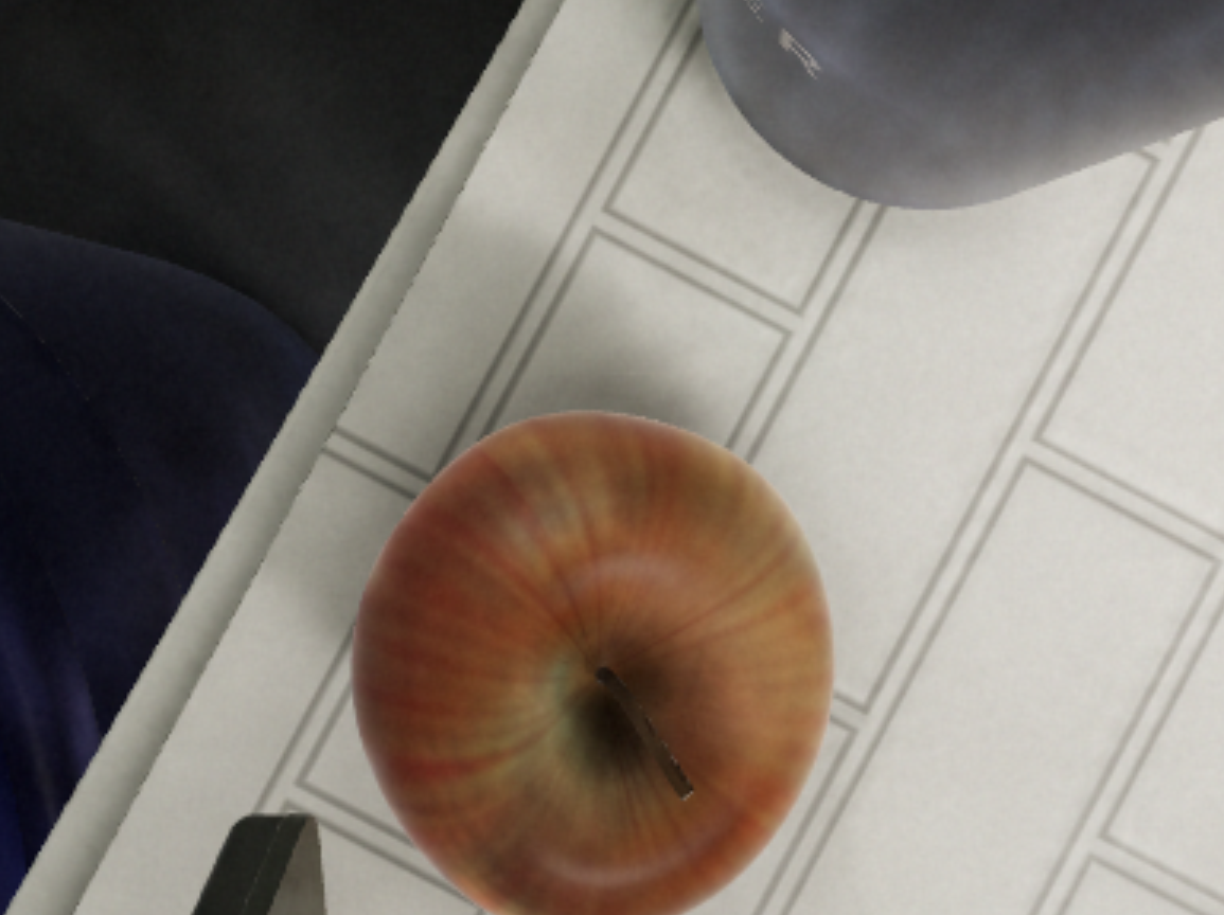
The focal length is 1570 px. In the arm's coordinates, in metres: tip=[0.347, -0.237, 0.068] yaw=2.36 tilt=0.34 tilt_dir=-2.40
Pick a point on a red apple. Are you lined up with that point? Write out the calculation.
Red apple: pixel (561, 725)
Spot straight below the gripper: (763, 694)
Gap right in the picture ~ -0.024 m
Gap up in the picture ~ -0.003 m
Picture right, in the arm's axes = (cos(yaw), sin(yaw)) = (cos(2.36), sin(2.36)) = (-0.710, 0.704)
Picture up, in the arm's axes = (-sin(yaw), cos(yaw)) = (-0.704, -0.710)
Move = gap right * picture right + gap up * picture up = -0.024 * (-0.710, 0.704) + (-0.003) * (-0.704, -0.710) = (0.019, -0.015) m
New position = tip + move = (0.347, -0.237) + (0.019, -0.015) = (0.366, -0.252) m
Length of the move = sqrt(0.019**2 + (-0.015)**2) = 0.024 m
Lined up (within 0.02 m)? 0.024 >= 0.02, so no
